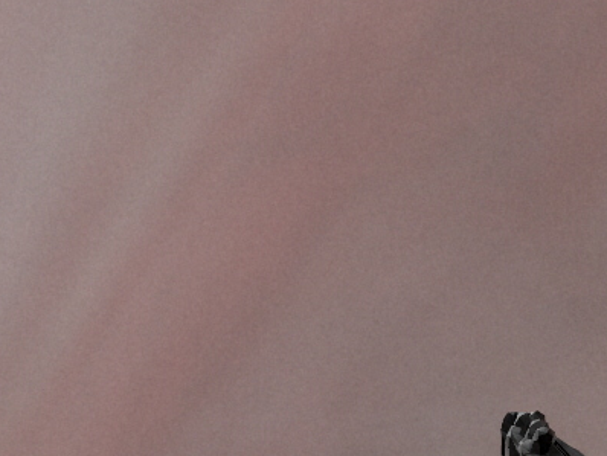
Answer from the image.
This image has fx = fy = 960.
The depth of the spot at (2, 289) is 23.1 cm.
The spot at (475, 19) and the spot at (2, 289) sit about 12.8 cm from each other.
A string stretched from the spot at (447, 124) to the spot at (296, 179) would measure 3.2 cm.
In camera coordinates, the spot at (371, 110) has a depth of 18.6 cm.
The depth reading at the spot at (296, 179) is 19.4 cm.
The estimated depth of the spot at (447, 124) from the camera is 18.1 cm.
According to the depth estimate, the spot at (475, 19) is 17.5 cm from the camera.
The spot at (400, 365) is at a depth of 19.5 cm.
